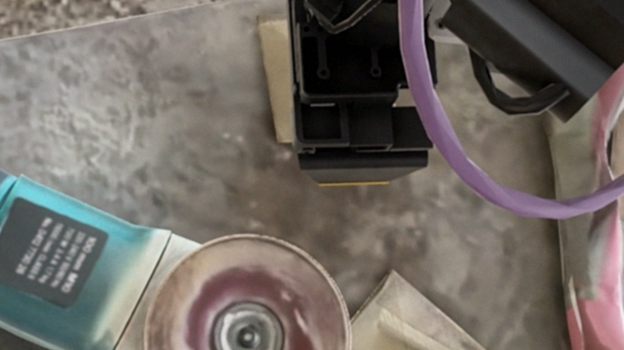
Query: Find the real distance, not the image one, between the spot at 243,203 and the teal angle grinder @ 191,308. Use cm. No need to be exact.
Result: 12 centimetres
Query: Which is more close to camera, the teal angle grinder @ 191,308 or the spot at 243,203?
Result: The teal angle grinder @ 191,308
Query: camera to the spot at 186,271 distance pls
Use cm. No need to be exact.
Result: 43 centimetres
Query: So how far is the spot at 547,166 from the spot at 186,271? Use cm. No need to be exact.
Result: 25 centimetres
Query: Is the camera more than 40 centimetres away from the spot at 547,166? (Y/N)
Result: Y
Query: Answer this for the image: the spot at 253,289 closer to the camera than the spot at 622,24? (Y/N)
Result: N
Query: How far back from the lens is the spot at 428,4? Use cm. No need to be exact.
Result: 43 centimetres
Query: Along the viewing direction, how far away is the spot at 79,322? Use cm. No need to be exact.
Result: 45 centimetres
